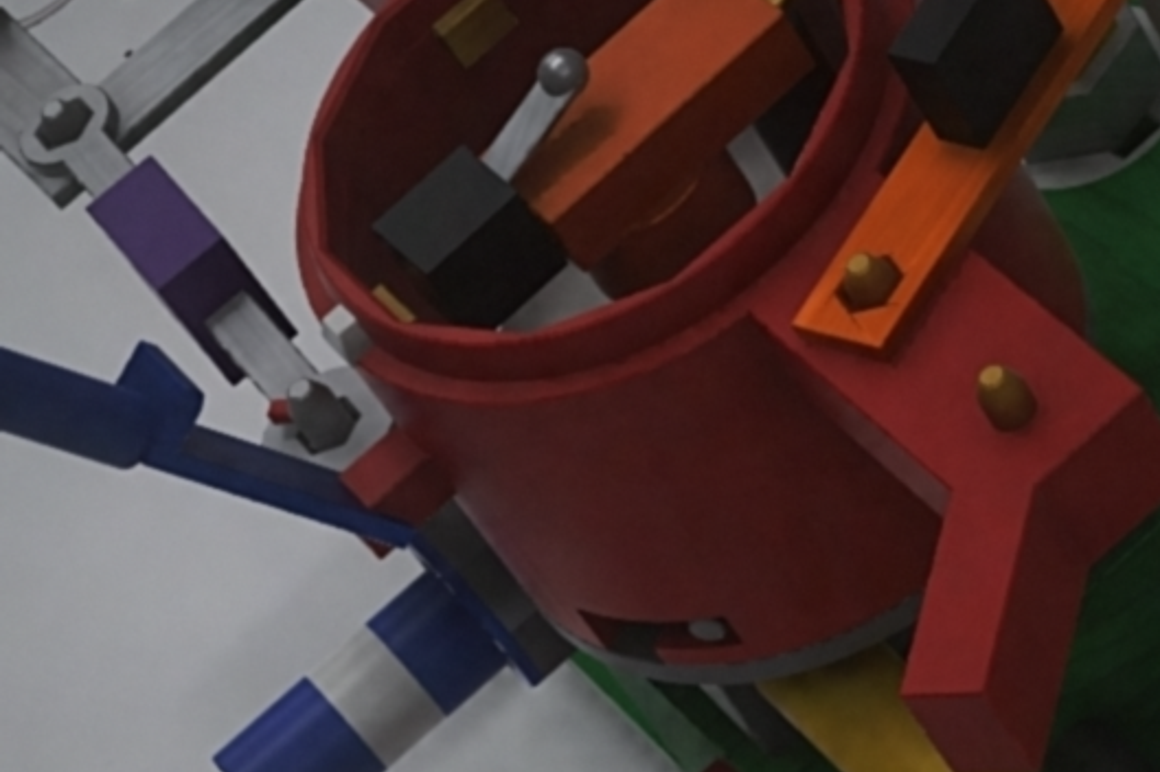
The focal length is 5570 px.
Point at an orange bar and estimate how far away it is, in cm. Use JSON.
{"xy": [981, 112], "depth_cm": 61.4}
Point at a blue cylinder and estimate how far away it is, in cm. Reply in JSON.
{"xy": [349, 748], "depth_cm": 70.2}
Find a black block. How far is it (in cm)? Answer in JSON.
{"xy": [433, 237], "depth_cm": 64.2}
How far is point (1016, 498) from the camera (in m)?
0.589
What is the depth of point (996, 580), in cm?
58.4
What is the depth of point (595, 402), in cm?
62.7
